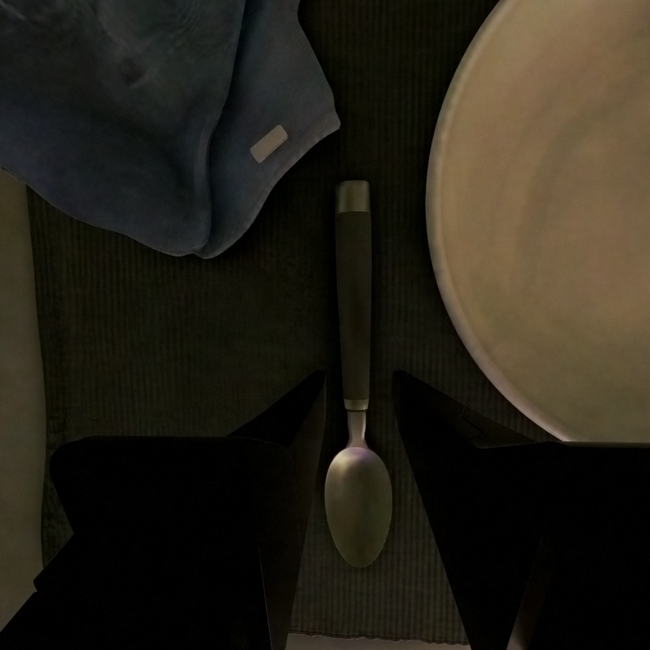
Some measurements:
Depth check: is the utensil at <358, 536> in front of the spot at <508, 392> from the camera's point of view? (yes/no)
no
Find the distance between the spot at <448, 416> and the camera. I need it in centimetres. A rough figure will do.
7 cm
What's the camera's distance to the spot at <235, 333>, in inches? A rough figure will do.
5 in
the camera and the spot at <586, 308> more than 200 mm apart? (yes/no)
no
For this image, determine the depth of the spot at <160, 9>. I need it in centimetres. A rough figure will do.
9 cm
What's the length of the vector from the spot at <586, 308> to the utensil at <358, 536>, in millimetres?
135 mm
